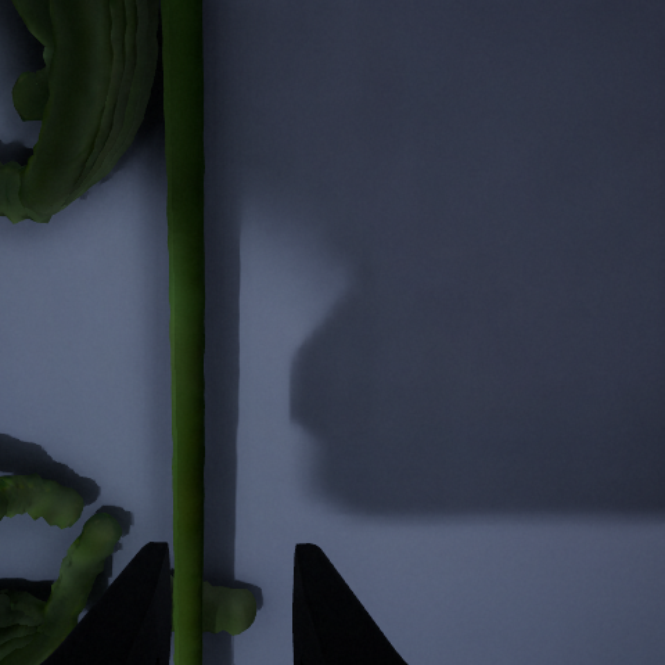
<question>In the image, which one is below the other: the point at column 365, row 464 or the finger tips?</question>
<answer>In the image, the finger tips are below the point at column 365, row 464.</answer>
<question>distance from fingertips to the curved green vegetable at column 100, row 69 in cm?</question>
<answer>Looks like 7.0 centimetres.</answer>
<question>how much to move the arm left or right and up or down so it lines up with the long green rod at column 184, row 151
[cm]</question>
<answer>0.8 centimetres left and 5.1 centimetres up in the tool frame.</answer>
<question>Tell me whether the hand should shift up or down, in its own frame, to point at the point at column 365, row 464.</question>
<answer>For pointing at the point at column 365, row 464, the required vertical shift in the gripper's frame is down.</answer>
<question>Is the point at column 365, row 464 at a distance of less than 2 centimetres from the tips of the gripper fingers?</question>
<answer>No</answer>
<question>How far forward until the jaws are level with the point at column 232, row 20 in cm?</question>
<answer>Something like 4.5 centimetres.</answer>
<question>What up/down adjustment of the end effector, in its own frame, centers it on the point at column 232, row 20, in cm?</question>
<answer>In the end effector's frame, the vertical correction needed to align with the point at column 232, row 20 is 6.8 centimetres up.</answer>
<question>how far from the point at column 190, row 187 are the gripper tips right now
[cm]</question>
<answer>5.6 centimetres, roughly.</answer>
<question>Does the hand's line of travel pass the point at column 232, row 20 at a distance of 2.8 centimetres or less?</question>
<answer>No</answer>
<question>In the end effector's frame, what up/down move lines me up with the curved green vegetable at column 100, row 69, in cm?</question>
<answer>The gripper's vertical error to the curved green vegetable at column 100, row 69, expressed in its own frame, is 6.5 centimetres up.</answer>
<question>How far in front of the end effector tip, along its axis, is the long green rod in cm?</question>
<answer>Something like 3.2 centimetres.</answer>
